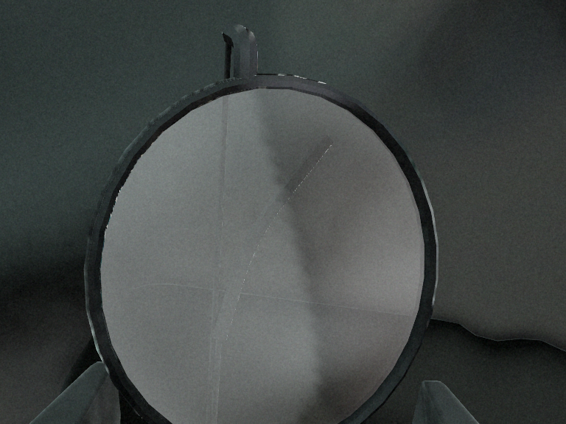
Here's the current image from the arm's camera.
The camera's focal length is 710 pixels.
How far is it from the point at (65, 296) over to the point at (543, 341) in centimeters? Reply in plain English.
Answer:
In the real scene, the point at (65, 296) and the point at (543, 341) are separated by 15.0 cm, point to point.
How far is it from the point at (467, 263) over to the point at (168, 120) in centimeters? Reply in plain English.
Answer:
In the real scene, the point at (467, 263) and the point at (168, 120) are separated by 15.9 cm, point to point.
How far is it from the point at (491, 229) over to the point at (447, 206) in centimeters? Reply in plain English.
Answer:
In the real scene, the point at (491, 229) and the point at (447, 206) are separated by 1.6 cm, point to point.
